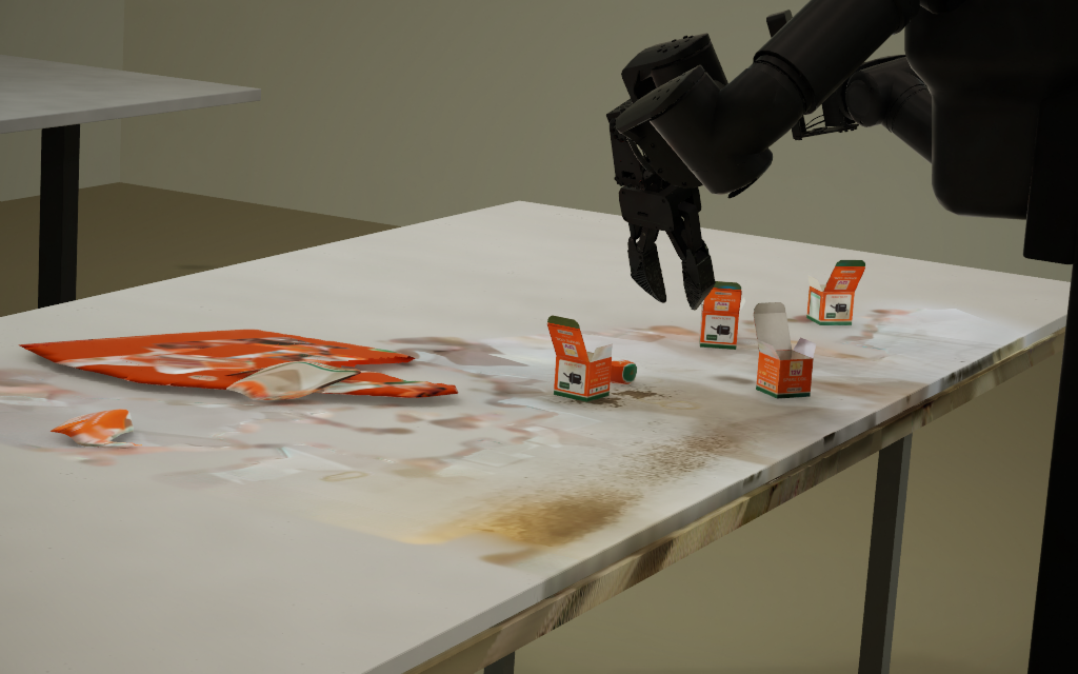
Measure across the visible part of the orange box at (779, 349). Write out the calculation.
Real span ≈ 6.7 cm
Opposite edges: (759, 351), (814, 348)
Apparent span = √((814 − 759)² + (351 − 348)²) = 55 px
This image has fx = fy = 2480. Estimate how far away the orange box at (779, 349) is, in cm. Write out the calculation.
Depth = focal length × real span ÷ apparent span = 2480 × 6.7 ÷ 55 = 302.1 cm
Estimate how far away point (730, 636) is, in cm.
481.2
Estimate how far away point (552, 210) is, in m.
4.28
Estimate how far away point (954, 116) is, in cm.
276.5
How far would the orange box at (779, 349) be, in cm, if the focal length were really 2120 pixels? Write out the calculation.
Depth = focal length × real span ÷ apparent span = 2120 × 6.7 ÷ 55 = 258.3 cm
